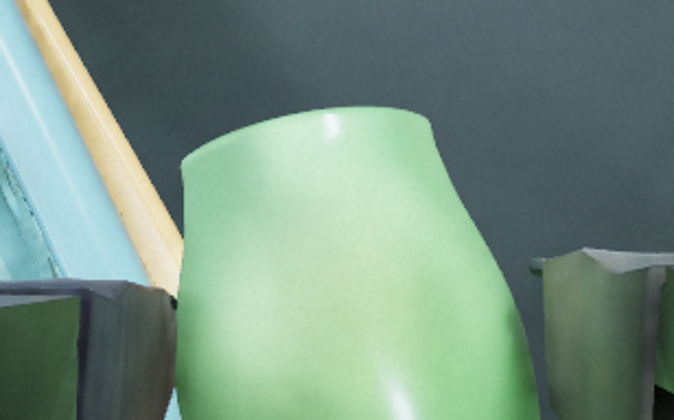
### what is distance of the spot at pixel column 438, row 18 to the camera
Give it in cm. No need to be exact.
That's 31 centimeters.

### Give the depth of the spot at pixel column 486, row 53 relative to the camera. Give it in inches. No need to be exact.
The depth is 12 inches.

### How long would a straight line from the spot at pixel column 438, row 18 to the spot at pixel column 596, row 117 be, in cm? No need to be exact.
Straight line: 5 centimeters.

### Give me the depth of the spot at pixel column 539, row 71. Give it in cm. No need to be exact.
About 31 centimeters.

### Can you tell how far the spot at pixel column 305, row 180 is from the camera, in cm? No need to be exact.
That's 11 centimeters.

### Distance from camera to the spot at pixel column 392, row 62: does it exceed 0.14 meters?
Yep.

